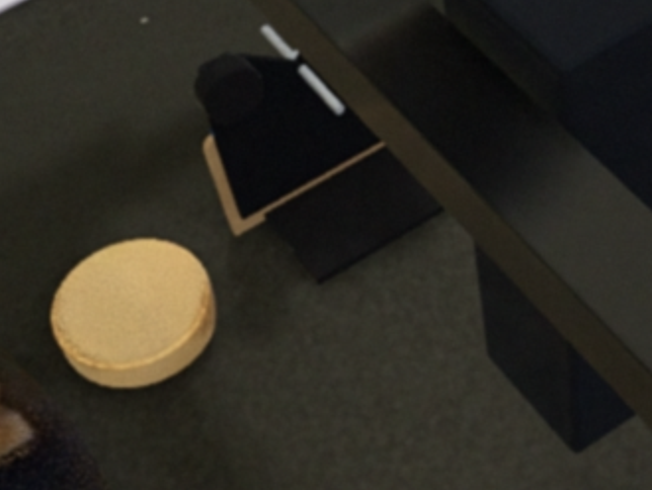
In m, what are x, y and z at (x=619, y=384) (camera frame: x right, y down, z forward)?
(0.055, 0.026, 0.253)

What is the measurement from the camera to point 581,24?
0.27m

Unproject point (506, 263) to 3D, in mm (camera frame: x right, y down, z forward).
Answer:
(37, 4, 275)

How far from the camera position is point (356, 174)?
578 millimetres

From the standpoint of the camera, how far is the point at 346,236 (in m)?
0.56

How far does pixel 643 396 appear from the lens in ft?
0.81

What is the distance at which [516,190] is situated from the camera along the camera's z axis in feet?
0.88

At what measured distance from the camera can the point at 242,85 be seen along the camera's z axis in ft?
1.64

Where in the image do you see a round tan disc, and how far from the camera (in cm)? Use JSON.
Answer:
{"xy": [149, 291], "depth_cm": 54.4}

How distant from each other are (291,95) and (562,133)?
26.8 cm

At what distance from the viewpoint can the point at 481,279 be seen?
14.75 inches

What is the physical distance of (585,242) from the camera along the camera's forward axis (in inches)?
10.09
